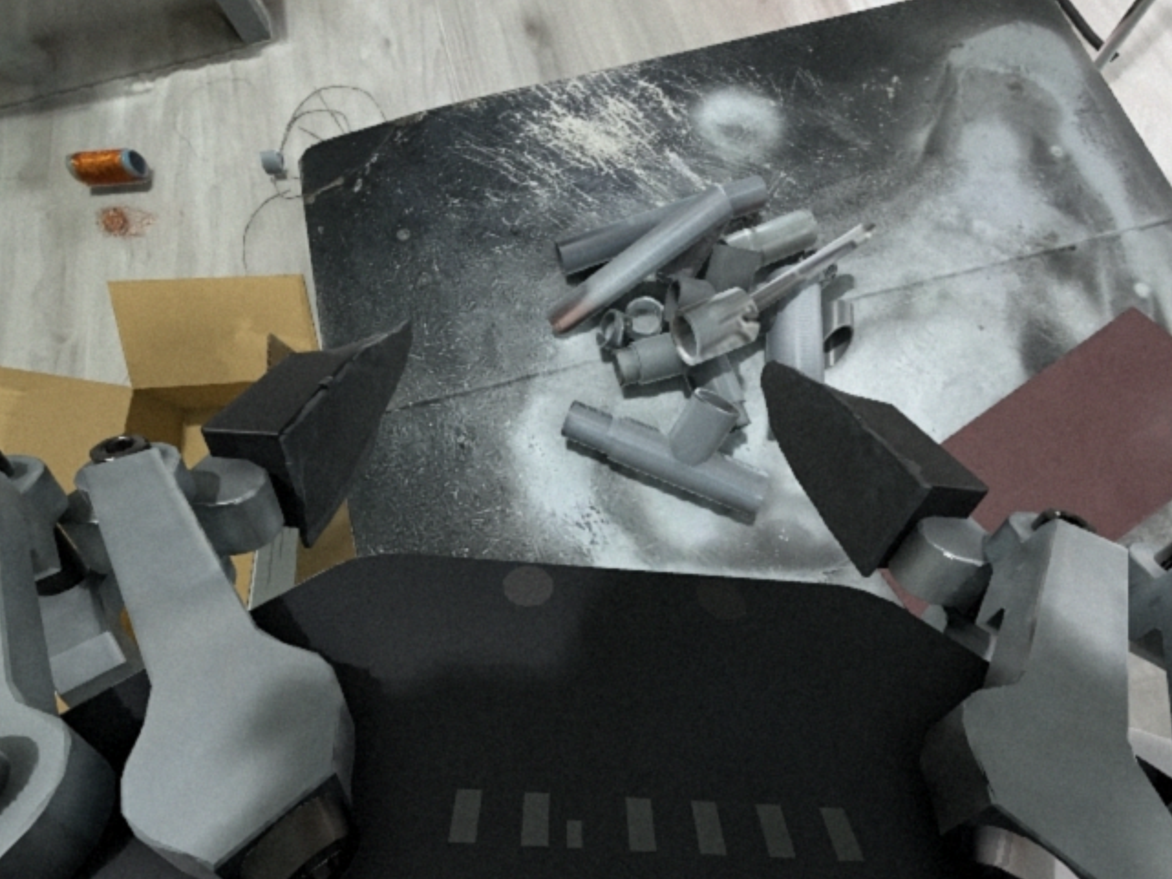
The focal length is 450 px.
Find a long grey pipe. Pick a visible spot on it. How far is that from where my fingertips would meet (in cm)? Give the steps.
Where the fingertips would meet: at (584, 336), depth ≈ 13.0 cm
Long grey pipe: at (671, 242), depth ≈ 26.3 cm
Ahead = object depth − fingertip depth = 26.3 − 13.0 = 13.3 cm
Right of the fingertips ≈ 5.7 cm
Down from the fingertips ≈ -8.7 cm
Total distance = √(ahead² + right² + down²) = √(13.3² + 5.7² + (-8.7)²) = 16.9 cm
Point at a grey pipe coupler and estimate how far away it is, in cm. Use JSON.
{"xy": [803, 232], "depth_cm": 28.7}
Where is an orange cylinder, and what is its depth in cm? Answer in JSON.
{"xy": [121, 159], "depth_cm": 61.1}
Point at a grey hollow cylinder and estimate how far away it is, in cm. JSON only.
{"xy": [723, 331], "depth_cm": 23.8}
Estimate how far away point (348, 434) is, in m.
0.086
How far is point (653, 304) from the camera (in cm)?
29.4
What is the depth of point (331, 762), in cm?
2.6
